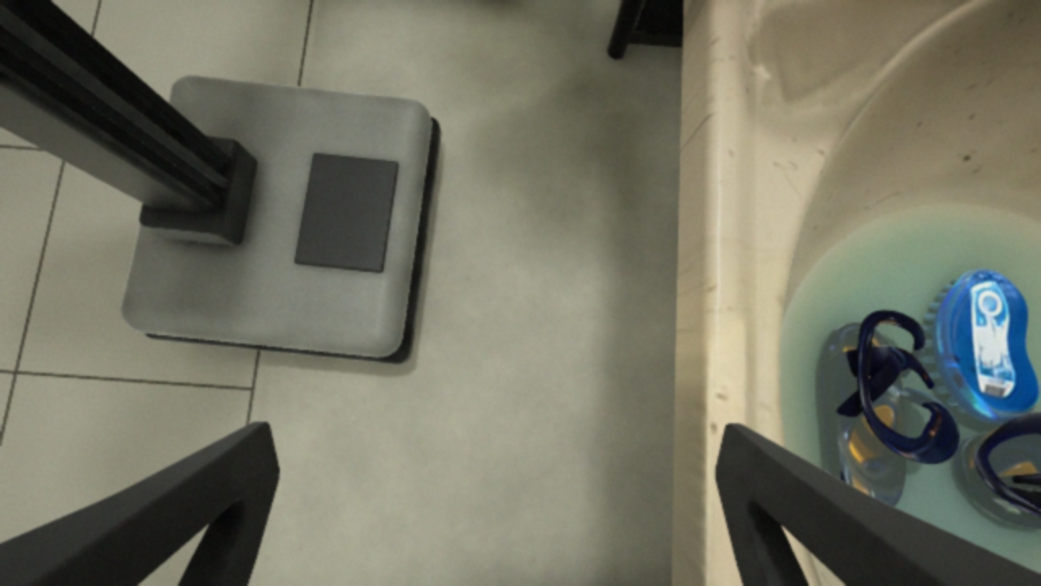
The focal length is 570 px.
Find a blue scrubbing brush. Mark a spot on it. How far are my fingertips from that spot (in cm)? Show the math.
Where the fingertips would meet: at (499, 446), depth: about 11.5 cm
Blue scrubbing brush: at (976, 319), depth: about 40.3 cm
Ahead = object depth - fingertip depth = 40.3 - 11.5 = 28.8 cm
Right of the fingertips: about 32.8 cm
Down from the fingertips: about -1.2 cm
Distance = sqrt(ahead^2 + right^2 + down^2) = sqrt(28.8^2 + 32.8^2 + (-1.2)^2) = 43.7 cm
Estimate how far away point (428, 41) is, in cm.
126.0
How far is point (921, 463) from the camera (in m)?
0.368
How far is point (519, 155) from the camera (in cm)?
121.9
